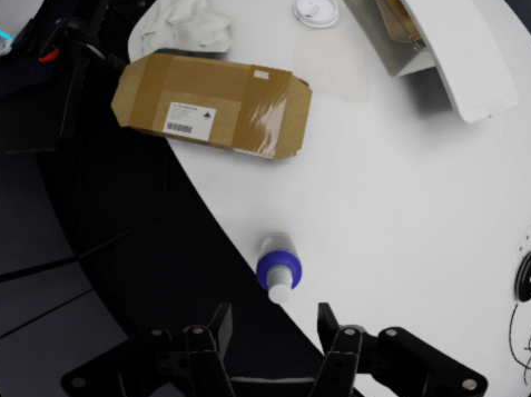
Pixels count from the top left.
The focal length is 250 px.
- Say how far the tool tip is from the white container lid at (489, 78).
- 0.446 m in a straight line.
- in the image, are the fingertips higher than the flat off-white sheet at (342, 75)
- No.
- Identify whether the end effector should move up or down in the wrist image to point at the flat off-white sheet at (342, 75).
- The gripper should go up.
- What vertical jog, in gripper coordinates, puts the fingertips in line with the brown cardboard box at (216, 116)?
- Shift 0.188 m up.
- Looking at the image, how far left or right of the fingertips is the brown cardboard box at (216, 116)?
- Roughly 0.085 m left.
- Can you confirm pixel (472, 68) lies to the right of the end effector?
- yes
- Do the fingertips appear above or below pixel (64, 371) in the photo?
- In the photo, the fingertips are above pixel (64, 371).
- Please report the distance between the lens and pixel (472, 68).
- I'd estimate 0.282 m.
